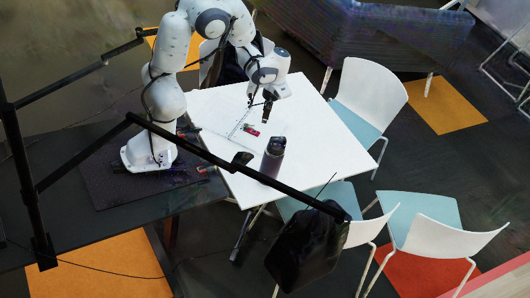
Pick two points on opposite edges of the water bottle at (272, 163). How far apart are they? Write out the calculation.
Real size: about 8.5 cm
Opposite edges: (261, 160), (280, 166)
Apparent size = sqrt((280 - 261)^2 + (166 - 160)^2) = 20 px
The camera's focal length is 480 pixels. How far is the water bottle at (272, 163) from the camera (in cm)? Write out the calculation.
Distance = focal length * real size / apparent size = 480 * 8.5 / 20 = 204.0 cm
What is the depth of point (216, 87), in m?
2.52
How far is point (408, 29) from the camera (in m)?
3.53
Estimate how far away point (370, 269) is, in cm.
282.1
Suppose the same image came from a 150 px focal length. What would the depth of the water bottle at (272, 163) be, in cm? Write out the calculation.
Distance = focal length * real size / apparent size = 150 * 8.5 / 20 = 63.8 cm
